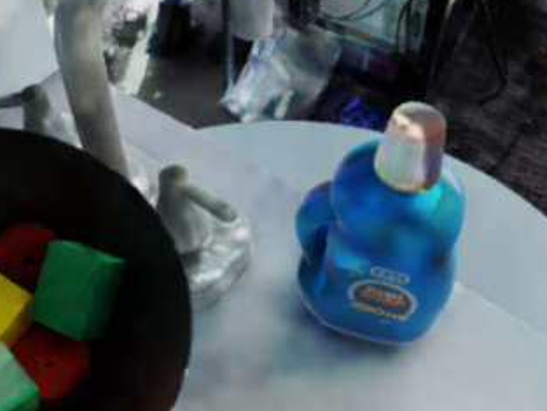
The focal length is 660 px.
Of the surface at (294, 95) and the blue bottle at (348, 233), the camera is farther from the surface at (294, 95).
The surface at (278, 404) lies at roughly 290mm from the camera.
Measured from the camera, the surface at (437, 0) sits behind the surface at (37, 72) by 1199mm.
As the crow flies, the surface at (334, 340) to the blue bottle at (348, 233) is 81mm.
In camera coordinates, the surface at (443, 317) has a depth of 318mm.
A straight line from the surface at (278, 404) to the surface at (437, 0) would be 1518mm long.
